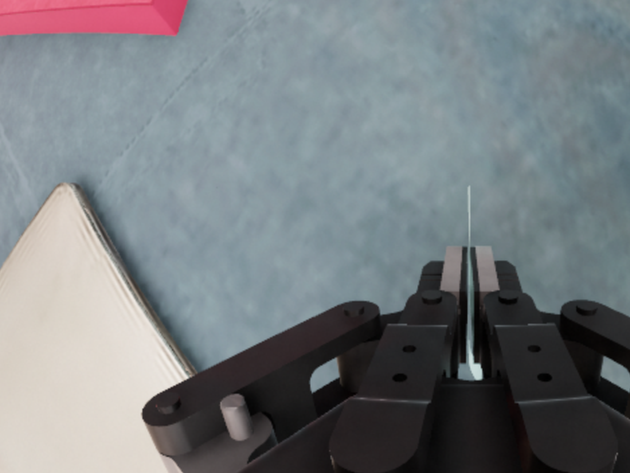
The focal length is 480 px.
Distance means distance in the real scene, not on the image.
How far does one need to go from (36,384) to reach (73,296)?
0.069 m

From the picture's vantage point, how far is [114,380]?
0.764 feet

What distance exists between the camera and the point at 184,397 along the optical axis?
8.8 centimetres

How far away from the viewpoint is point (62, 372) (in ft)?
0.800

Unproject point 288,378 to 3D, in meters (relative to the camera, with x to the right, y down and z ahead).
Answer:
(-0.006, 0.028, 0.095)

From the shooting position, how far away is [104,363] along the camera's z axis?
0.767 feet

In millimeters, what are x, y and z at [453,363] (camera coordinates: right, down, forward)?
(33, 31, 111)

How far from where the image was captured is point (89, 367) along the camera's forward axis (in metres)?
0.237

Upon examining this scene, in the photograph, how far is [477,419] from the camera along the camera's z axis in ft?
0.229

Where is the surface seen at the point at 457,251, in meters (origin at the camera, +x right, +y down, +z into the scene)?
(0.043, 0.004, 0.142)

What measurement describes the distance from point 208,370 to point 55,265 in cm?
18.7

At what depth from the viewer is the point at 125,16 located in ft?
0.721

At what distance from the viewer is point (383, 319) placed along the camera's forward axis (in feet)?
0.380

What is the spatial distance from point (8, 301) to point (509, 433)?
0.288 meters

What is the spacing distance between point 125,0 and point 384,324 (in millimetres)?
202

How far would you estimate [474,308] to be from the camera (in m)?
0.116
